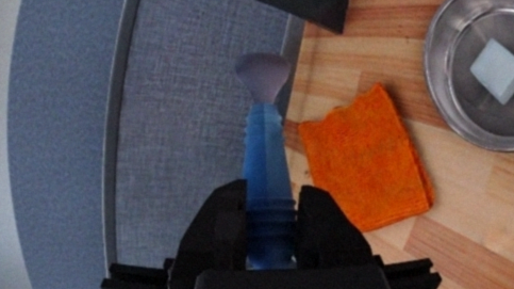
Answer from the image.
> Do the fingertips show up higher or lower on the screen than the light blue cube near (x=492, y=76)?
Lower.
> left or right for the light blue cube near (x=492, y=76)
Right.
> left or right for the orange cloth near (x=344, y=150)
Right.
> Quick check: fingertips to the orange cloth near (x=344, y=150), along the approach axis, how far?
4.6 inches.
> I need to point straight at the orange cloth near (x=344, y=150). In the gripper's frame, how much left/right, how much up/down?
Right 2.7 inches, down 0.9 inches.
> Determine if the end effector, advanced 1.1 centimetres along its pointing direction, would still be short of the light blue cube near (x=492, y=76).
Yes.
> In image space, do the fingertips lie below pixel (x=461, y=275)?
No.
